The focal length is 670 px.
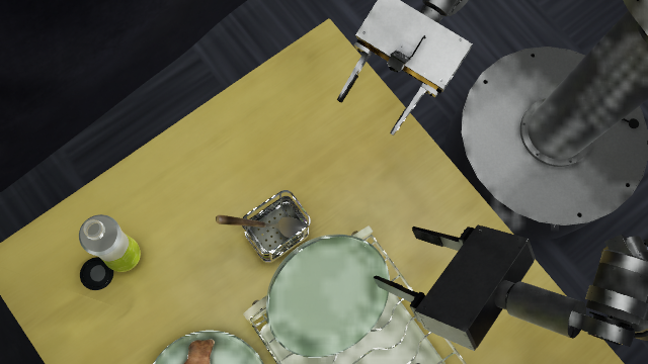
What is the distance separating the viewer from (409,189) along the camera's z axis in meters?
1.242

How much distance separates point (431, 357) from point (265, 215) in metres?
0.379

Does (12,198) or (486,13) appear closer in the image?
(12,198)

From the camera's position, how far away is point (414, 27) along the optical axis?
41.51 inches

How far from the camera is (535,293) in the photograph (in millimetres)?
837

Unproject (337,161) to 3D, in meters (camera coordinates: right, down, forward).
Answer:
(0.026, -0.039, 1.251)

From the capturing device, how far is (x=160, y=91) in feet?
6.796

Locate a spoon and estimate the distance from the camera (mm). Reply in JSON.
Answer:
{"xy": [292, 228], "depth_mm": 1189}

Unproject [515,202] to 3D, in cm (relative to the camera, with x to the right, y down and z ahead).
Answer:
(50.0, 5.4, 174.1)

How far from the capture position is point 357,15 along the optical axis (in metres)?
2.169

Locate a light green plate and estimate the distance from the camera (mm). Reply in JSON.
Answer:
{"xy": [335, 271], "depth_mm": 1071}

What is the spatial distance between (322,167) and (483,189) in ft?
2.220

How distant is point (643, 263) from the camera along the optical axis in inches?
29.99

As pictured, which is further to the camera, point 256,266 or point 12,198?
point 12,198

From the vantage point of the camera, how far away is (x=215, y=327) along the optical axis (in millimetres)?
1161

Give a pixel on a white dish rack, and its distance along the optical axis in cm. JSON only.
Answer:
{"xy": [257, 305], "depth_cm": 106.5}

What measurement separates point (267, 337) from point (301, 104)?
1.438ft

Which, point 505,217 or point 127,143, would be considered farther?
point 127,143

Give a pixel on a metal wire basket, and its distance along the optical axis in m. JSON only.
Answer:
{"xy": [275, 244], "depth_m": 1.194}

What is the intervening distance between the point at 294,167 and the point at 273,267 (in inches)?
7.49

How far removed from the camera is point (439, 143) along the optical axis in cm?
206.2
